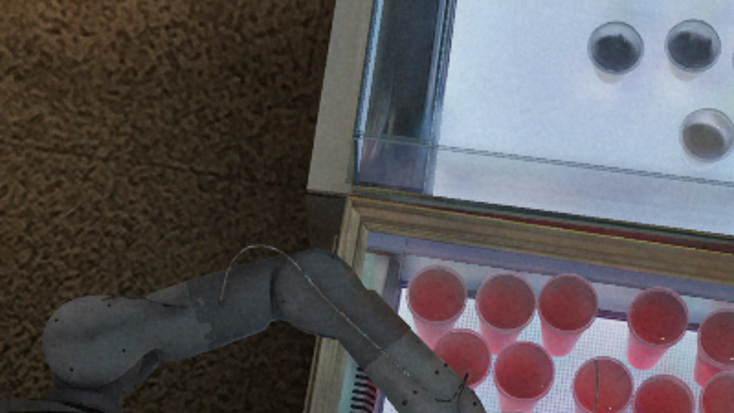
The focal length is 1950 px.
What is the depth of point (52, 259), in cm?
365.8
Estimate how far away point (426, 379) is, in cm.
245.2
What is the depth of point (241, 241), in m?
3.693
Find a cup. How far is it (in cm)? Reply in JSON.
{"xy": [696, 57], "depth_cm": 307.3}
